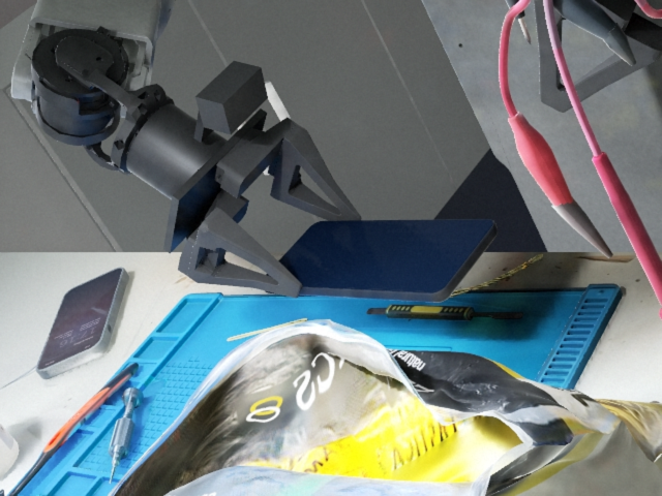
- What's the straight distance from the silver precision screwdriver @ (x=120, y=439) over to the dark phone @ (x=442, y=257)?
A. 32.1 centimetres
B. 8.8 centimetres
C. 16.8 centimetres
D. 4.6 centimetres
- A
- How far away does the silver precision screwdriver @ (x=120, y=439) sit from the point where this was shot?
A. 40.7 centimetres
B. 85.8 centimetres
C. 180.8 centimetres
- B
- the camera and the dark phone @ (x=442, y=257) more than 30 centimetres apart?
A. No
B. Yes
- B
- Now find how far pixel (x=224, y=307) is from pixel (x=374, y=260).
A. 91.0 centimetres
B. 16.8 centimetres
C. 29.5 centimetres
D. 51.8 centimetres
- C
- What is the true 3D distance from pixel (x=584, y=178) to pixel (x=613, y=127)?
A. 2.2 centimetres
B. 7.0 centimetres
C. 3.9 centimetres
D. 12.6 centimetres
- B
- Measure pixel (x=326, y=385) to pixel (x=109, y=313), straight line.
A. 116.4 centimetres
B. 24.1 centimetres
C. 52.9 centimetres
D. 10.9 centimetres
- C
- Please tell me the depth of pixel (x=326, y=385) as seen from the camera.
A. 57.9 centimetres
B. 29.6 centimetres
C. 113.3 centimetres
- A
